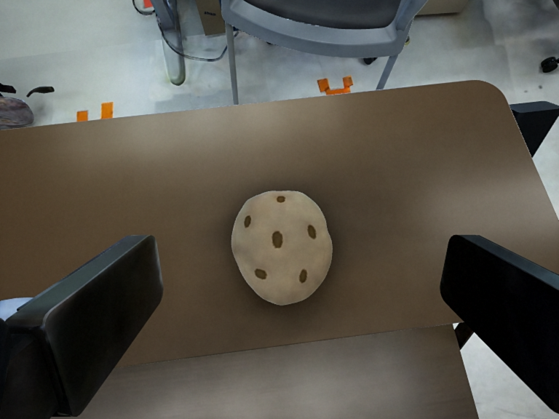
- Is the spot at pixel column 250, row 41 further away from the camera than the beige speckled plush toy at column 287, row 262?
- yes
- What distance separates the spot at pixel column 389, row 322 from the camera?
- ~5.3 inches
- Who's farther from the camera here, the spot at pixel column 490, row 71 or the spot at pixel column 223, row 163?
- the spot at pixel column 490, row 71
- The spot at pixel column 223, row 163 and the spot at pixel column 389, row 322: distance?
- ~5.1 inches
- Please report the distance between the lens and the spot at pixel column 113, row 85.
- ~46.0 inches
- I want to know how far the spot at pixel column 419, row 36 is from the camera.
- ~49.4 inches
